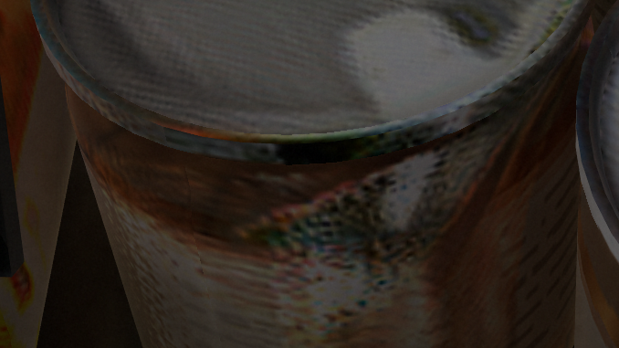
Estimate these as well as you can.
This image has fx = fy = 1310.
Question: Along the approach vector, what's the offset from the TCP to the spot at (232, 340) (m)? Use a full sentence.
Answer: In the pointing direction, the distance still to close between the jaws and the spot at (232, 340) is 0.097m.

Question: With a tolerance of 0.05m, is the gripper pointed at the spot at (232, 340)? (yes/no)
Answer: No

